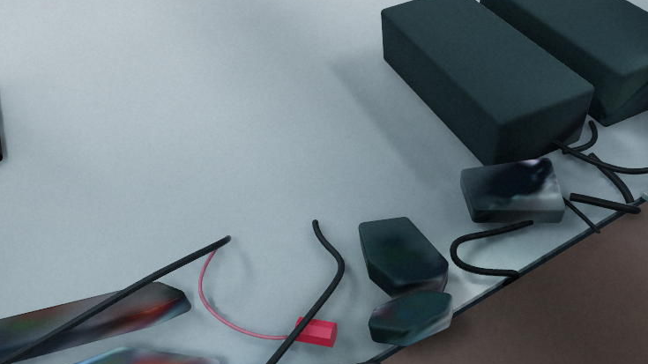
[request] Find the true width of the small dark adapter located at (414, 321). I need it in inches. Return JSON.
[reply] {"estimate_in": 1.1}
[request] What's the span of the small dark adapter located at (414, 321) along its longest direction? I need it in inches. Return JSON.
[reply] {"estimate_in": 2.2}
